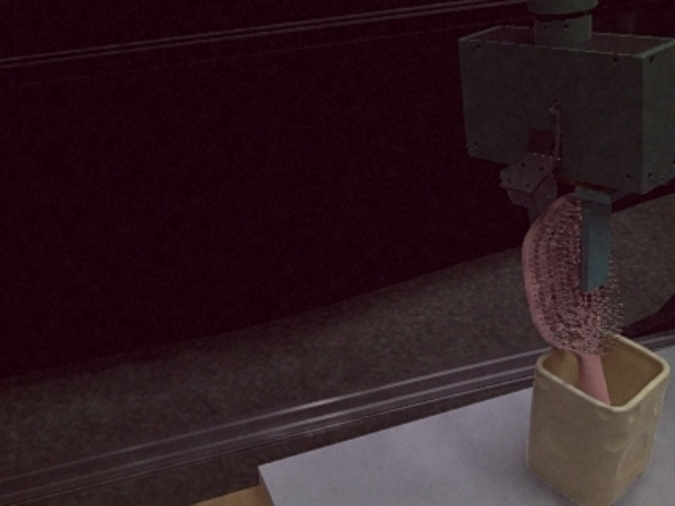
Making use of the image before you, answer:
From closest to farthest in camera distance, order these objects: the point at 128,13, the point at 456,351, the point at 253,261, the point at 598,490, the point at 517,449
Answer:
the point at 598,490, the point at 517,449, the point at 128,13, the point at 253,261, the point at 456,351

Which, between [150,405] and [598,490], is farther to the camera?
[150,405]

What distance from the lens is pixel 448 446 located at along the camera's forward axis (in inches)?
30.86

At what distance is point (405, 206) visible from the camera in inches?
73.05

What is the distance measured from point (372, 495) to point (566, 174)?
306mm

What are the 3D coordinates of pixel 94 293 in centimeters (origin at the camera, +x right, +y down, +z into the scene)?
(-44.2, 7.3, 166.5)

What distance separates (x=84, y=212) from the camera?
1.59m

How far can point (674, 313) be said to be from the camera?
1.85m

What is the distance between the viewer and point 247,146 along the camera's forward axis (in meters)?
1.62

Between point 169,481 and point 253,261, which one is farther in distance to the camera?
point 253,261

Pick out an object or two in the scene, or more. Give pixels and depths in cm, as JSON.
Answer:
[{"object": "pink hairbrush", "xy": [546, 277], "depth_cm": 66.5}]

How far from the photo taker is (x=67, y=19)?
142.7 cm

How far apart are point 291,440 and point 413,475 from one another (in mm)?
948

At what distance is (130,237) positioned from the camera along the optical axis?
1.64 metres

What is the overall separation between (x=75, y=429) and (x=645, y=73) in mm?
1425

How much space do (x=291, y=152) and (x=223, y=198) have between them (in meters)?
0.15

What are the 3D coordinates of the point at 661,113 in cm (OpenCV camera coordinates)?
(19.9, -8.6, 56.3)

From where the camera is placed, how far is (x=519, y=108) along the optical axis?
2.052ft
